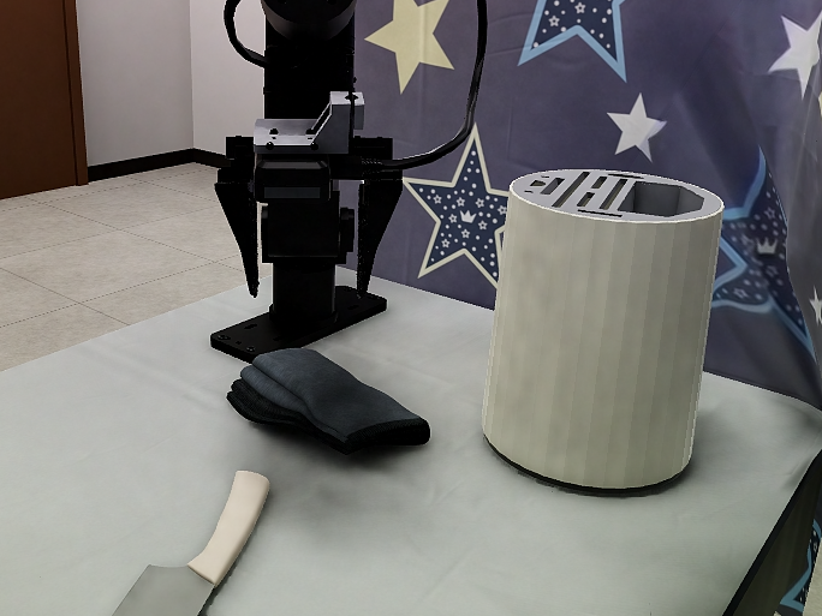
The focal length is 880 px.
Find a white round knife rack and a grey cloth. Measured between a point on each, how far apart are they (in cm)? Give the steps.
White round knife rack: pixel (603, 374), depth ≈ 58.8 cm
Grey cloth: pixel (316, 398), depth ≈ 68.2 cm
Difference across the image ≈ 19.7 cm
Depth difference = 68.2 - 58.8 = 9.4 cm
Total distance = √(difference across the image² + depth difference²) = √(19.7² + 9.4²) = 21.8 cm
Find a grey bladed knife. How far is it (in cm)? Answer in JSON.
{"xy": [190, 597], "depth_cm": 50.1}
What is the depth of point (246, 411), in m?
0.71
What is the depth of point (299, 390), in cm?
69.1
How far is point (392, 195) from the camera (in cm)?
53.5
